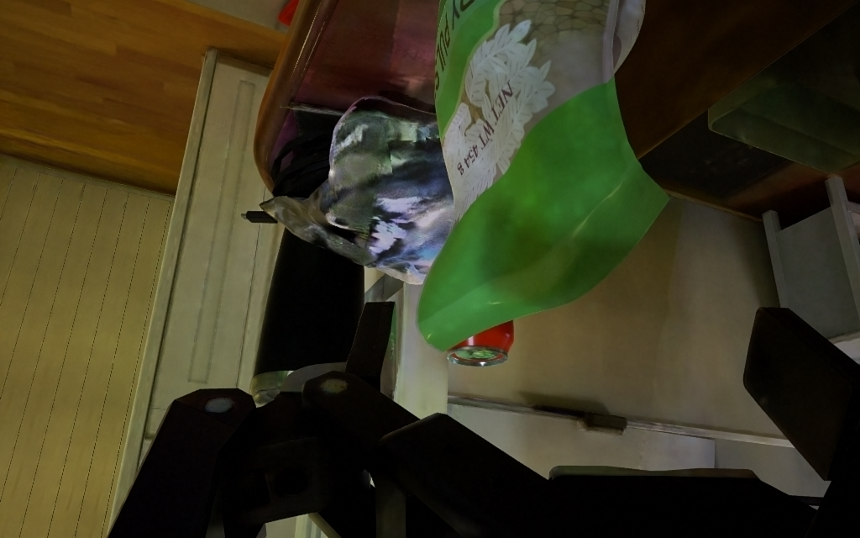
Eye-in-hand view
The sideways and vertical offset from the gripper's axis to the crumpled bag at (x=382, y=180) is 2.7 inches left and 1.0 inches down.
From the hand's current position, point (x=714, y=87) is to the right.
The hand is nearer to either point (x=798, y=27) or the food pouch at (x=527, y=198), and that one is the food pouch at (x=527, y=198).
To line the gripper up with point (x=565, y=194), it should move 0.0 inches right and 1.2 inches up.
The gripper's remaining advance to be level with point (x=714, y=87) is 11.5 inches.
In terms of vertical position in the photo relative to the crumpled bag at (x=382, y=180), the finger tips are further down.
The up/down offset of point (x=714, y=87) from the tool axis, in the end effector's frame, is 1.2 inches up.
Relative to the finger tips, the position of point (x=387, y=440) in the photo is lower.
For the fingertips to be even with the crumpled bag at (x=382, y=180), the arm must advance 10.4 inches.
